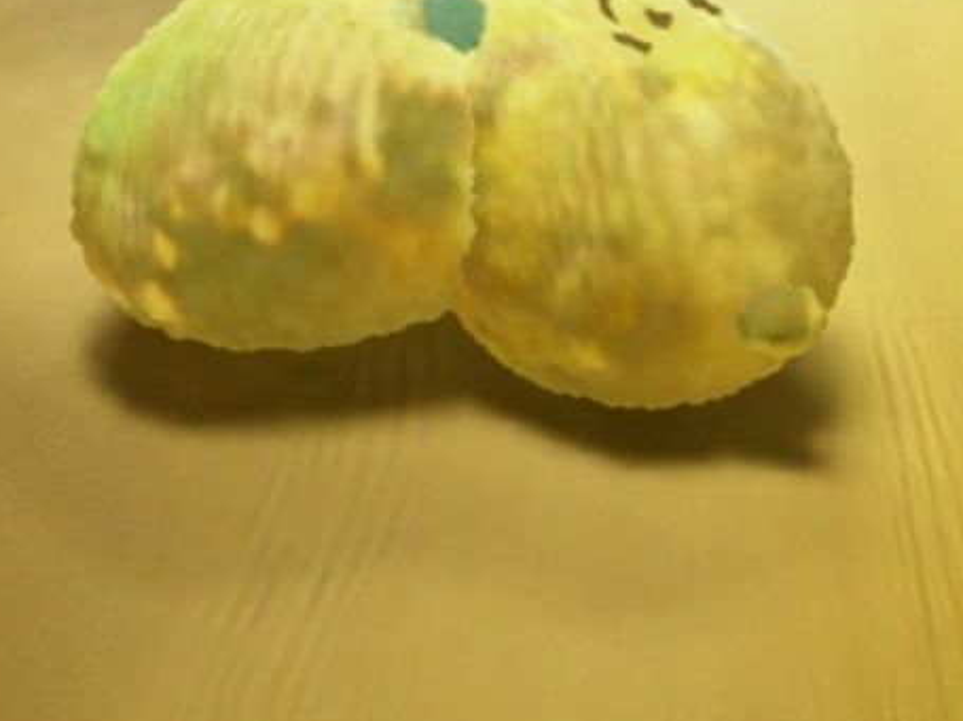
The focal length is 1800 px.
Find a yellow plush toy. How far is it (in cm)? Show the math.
Location: (657, 223)
Edge pixels: (93, 106), (852, 218)
Apparent size = √((852 − 93)² + (218 − 106)²) = 767 px
True size ≈ 19.4 cm
Depth = focal length × true size ÷ apparent size = 1800 × 19.4 ÷ 767 = 45.5 cm
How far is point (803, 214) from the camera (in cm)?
44.9
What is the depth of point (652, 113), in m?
0.438
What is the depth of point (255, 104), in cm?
43.8
